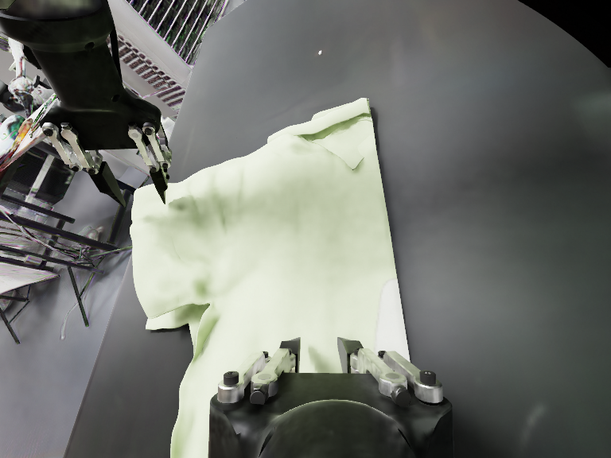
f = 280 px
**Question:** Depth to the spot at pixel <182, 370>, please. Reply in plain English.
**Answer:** Close to 30.2 cm.

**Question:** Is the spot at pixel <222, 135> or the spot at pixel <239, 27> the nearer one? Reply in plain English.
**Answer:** The spot at pixel <222, 135>.

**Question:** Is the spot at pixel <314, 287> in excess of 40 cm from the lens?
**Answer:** No.

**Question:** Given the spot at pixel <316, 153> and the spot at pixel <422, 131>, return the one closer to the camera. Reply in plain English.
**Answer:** I'd say the spot at pixel <422, 131>.

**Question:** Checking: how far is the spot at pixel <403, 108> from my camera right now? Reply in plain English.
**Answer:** That's 29.2 cm.

